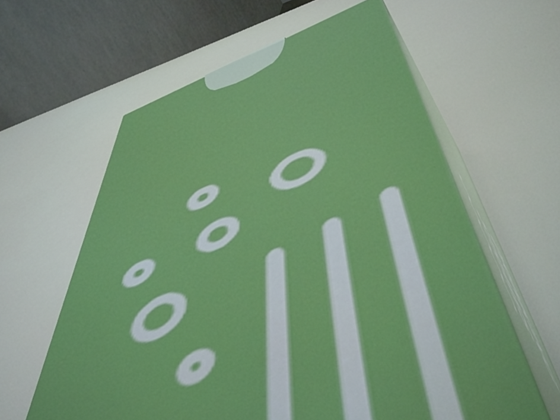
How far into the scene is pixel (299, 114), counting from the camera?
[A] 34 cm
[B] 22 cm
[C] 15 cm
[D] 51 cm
C
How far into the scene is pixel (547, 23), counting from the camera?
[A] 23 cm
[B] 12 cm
A
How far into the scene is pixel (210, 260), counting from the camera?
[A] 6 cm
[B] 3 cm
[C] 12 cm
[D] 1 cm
C
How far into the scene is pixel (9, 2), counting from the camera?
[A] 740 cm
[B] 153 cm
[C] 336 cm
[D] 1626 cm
B
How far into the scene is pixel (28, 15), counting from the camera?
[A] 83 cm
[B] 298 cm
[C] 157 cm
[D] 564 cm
C
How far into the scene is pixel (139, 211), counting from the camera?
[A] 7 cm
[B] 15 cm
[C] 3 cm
B
